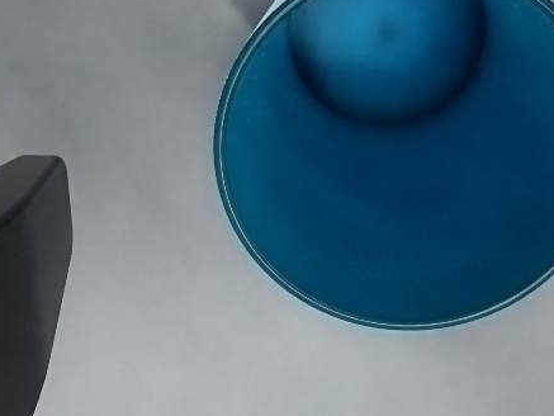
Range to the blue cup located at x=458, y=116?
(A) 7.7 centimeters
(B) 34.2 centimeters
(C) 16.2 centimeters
C
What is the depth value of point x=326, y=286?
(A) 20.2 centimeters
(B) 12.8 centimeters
B
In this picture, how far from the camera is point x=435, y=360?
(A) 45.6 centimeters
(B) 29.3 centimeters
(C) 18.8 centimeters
C
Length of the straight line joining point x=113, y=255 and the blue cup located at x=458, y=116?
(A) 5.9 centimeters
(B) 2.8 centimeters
A
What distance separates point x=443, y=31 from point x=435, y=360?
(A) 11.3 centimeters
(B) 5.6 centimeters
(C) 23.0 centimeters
B
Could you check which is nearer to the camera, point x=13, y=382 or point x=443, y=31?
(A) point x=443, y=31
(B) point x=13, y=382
B
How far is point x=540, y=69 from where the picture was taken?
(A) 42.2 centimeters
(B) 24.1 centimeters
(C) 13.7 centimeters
C
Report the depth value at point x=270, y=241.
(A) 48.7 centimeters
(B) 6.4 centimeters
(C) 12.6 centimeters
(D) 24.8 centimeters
C
